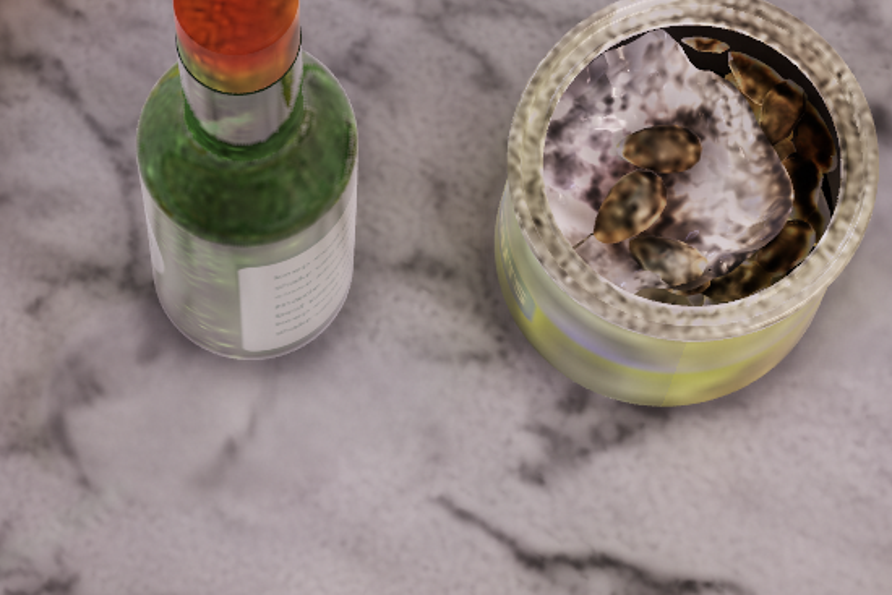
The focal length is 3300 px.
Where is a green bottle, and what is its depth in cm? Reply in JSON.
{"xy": [219, 227], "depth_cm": 71.4}
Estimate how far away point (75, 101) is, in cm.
82.6
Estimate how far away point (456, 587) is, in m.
0.785
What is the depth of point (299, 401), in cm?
80.0
